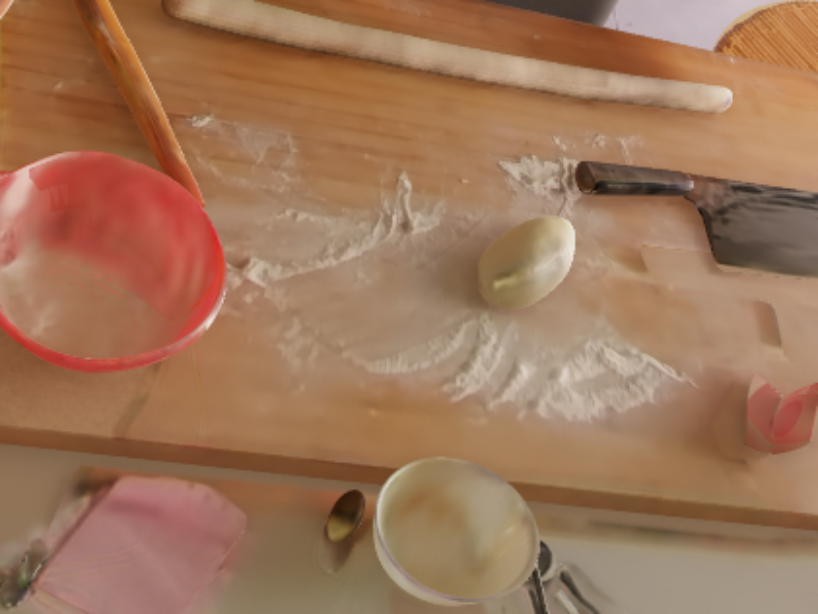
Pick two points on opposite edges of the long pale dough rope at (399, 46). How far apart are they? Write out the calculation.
Physical span ≈ 50.8 cm
Edges: (161, 0), (726, 109)
Span in pixels = √((726 − 161)² + (109 − 0)²) = 575 px
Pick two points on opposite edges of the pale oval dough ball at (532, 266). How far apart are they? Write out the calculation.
Physical span ≈ 5.6 cm
Edges: (501, 235), (553, 287)
Span in pixels = √((553 − 501)² + (287 − 235)²) = 74 px
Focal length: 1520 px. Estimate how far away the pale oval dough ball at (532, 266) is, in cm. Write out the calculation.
Depth = focal length × physical span / span in pixels = 1520 × 5.6 / 74 = 115.0 cm
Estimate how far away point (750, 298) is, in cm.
124.5
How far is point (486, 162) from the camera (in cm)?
123.3
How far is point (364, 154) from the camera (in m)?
1.191
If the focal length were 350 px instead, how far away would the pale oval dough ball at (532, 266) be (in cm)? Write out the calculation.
Depth = focal length × physical span / span in pixels = 350 × 5.6 / 74 = 26.5 cm
